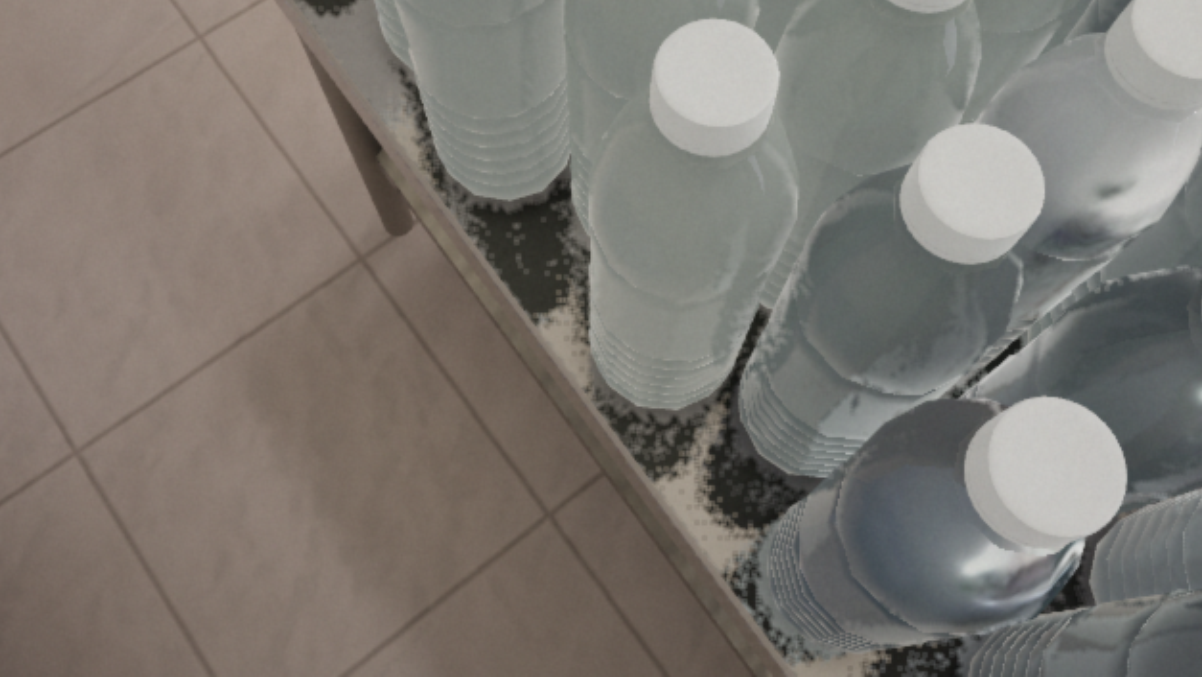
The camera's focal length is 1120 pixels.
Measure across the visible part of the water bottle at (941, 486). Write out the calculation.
True span ≈ 5.6 cm
Opposite edges: (928, 400), (964, 636)
Span in pixels = √((964 − 928)² + (636 − 400)²) = 239 px
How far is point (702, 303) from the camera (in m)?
0.312
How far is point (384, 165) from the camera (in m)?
1.218
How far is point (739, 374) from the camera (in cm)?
44.2
